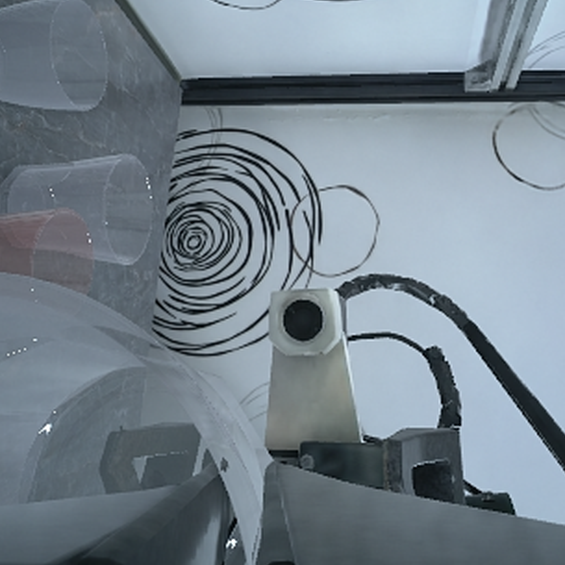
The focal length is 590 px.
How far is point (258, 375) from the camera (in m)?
0.738
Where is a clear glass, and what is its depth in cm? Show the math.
Location: (30, 73)
Opposite edges: (30, 1), (30, 107)
Apparent size = 107 - 1 = 106 px
Real size ≈ 6.6 cm
Distance = focal length * real size / apparent size = 590 * 6.6 / 106 = 36.7 cm
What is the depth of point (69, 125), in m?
0.527
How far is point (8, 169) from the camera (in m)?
0.446
